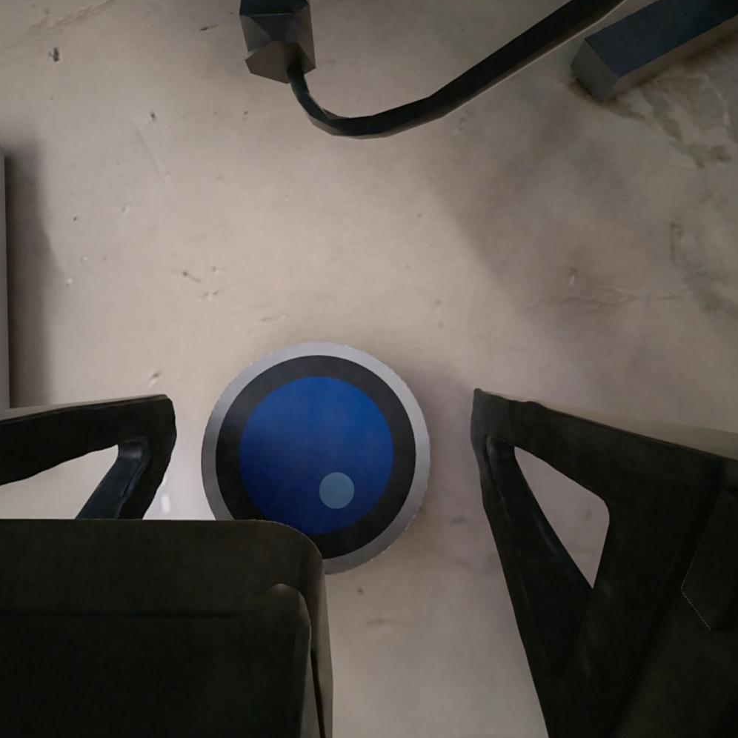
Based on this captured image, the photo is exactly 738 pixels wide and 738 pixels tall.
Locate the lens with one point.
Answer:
(292,430)

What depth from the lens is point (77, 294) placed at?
14.9 cm

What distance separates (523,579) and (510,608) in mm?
69

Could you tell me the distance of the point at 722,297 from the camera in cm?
15.0

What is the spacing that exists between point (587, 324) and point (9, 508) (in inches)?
8.42

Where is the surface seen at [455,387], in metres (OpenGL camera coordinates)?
(0.031, -0.007, -0.142)

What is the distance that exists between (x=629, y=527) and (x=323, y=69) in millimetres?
198

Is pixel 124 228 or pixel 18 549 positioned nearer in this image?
pixel 18 549

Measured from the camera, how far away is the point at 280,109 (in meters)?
0.165

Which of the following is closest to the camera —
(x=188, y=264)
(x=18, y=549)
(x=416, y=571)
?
(x=18, y=549)

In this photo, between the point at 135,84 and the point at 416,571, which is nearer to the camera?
the point at 416,571

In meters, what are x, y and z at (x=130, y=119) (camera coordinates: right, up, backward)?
(-0.099, 0.103, -0.164)

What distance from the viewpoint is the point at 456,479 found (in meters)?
0.136

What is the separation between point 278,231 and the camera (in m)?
0.154

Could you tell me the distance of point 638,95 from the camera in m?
0.168

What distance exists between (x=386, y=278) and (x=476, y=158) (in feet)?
0.208

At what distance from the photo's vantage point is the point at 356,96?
0.548ft

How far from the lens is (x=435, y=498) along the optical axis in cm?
13.4
